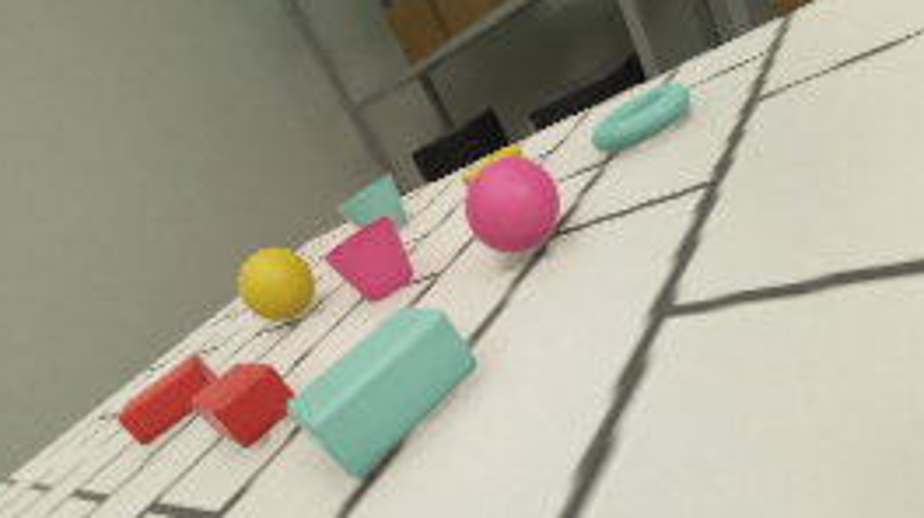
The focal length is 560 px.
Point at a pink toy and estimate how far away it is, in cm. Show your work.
Position in the image: (372, 250)
Edges: (346, 281), (402, 244)
Span in the image = sqrt((402 - 346)^2 + (281 - 244)^2) = 67 px
Actual span ≈ 3.5 cm
Depth = focal length * actual span / span in the image = 560 * 3.5 / 67 = 29.3 cm
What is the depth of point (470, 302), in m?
0.226
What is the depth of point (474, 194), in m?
0.221
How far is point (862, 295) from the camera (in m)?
0.109
